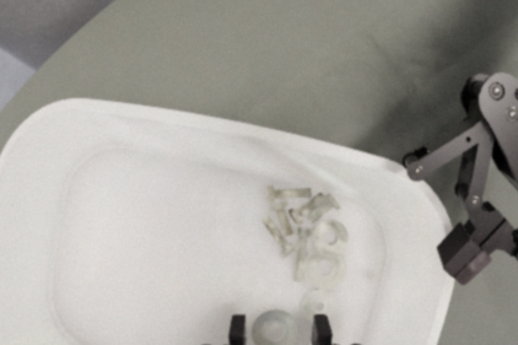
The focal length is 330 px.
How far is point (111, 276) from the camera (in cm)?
19.8
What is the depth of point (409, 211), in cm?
15.9
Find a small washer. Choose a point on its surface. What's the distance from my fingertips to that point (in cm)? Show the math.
Where the fingertips would meet: at (279, 331), depth ~ 17.4 cm
Small washer: at (324, 285), depth ~ 19.5 cm
Forward = object depth - fingertip depth = 19.5 - 17.4 = 2.1 cm
Right of the fingertips ~ 2.8 cm
Down from the fingertips ~ -2.1 cm
Distance = sqrt(forward**2 + right**2 + down**2) = sqrt(2.1**2 + 2.8**2 + (-2.1)**2) = 4.1 cm
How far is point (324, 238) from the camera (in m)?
0.20
